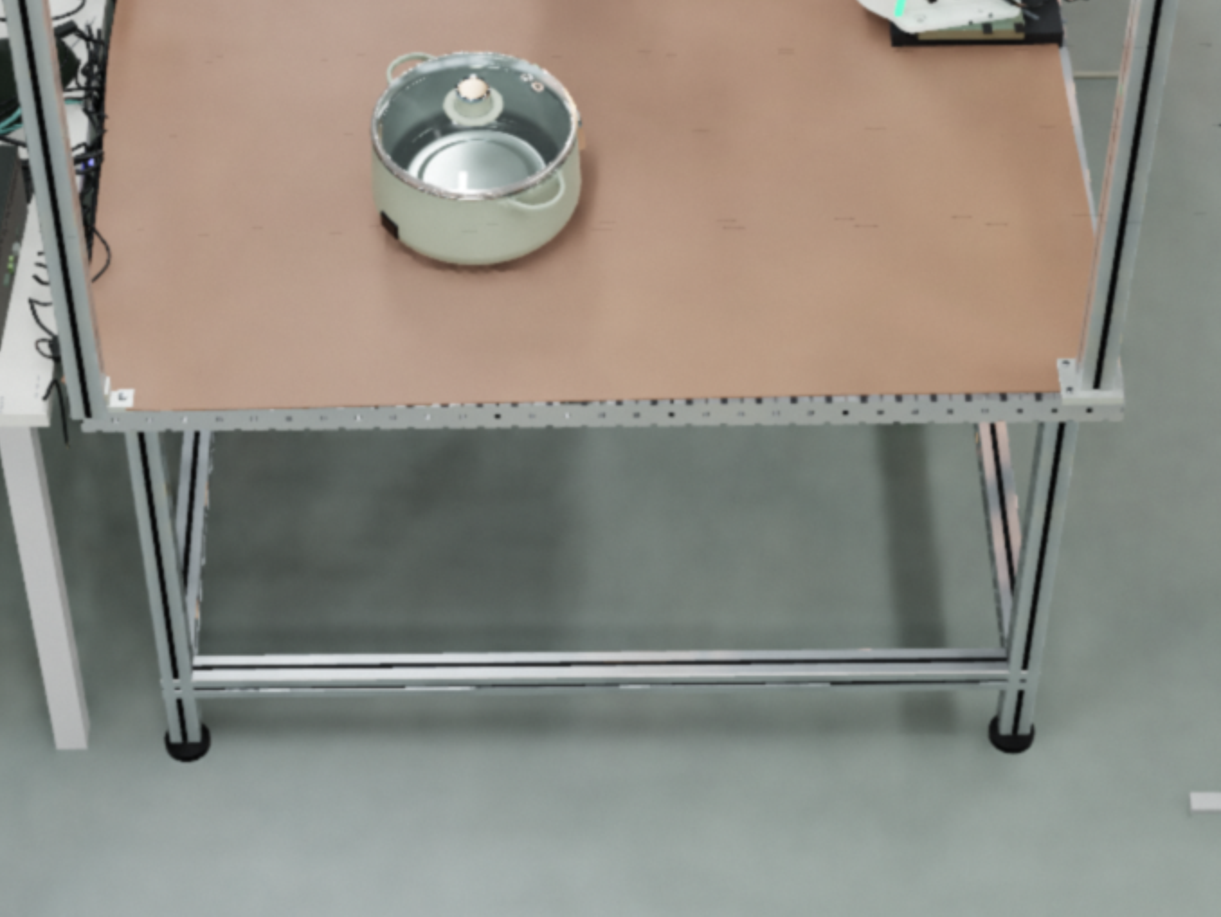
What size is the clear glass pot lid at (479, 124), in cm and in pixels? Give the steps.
Physical size ≈ 24.4 cm
Edges: (370, 124), (578, 124)
Size in pixels = 578 - 370 = 208 px
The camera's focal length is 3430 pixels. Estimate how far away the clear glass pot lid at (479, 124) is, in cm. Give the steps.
Distance = focal length * physical size / size in pixels = 3430 * 24.4 / 208 = 402.4 cm
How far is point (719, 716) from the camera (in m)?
4.519
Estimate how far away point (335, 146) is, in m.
4.209
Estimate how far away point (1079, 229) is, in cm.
410.4
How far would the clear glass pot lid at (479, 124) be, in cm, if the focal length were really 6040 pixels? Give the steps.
Distance = focal length * physical size / size in pixels = 6040 * 24.4 / 208 = 708.5 cm
